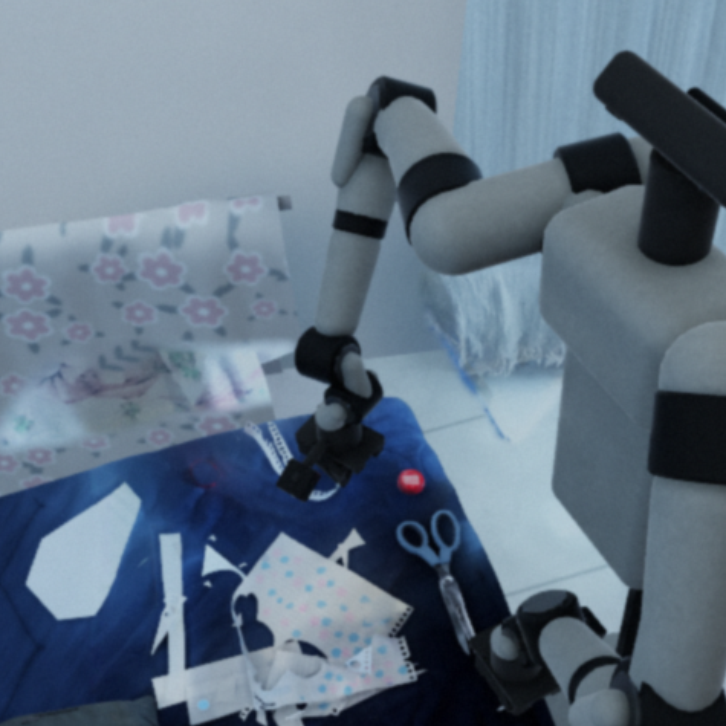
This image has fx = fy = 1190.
Estimate the real-world distance between the spotted white paper sheet at (318, 612) and the spot at pixel (552, 314).
Answer: Approximately 60 centimetres
Tell me the distance between the spot at pixel (233, 366) and the spot at pixel (662, 583).
Answer: Approximately 121 centimetres
the spotted white paper sheet at (318, 612) further than 70 centimetres from cam
Yes or no?
Answer: Yes
The spot at pixel (213, 237) and the spot at pixel (552, 314): which is further from the camera?
Answer: The spot at pixel (213, 237)
closer to camera: the spot at pixel (231, 547) or the spot at pixel (233, 366)?
Answer: The spot at pixel (231, 547)
